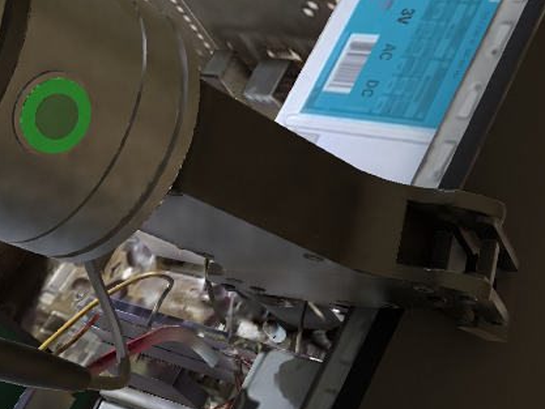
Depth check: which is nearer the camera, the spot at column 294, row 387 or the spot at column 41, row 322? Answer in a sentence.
That would be the spot at column 294, row 387.
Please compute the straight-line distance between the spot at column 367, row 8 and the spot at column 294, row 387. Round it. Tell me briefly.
Just about 6 inches.
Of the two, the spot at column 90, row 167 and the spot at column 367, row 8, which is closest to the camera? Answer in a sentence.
It looks like the spot at column 90, row 167 is nearer.
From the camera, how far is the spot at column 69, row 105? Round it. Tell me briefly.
Somewhere near 8 inches.
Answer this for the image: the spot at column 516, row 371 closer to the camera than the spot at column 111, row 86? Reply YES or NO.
NO.
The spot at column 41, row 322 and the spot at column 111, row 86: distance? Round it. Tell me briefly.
Just about 17 inches.
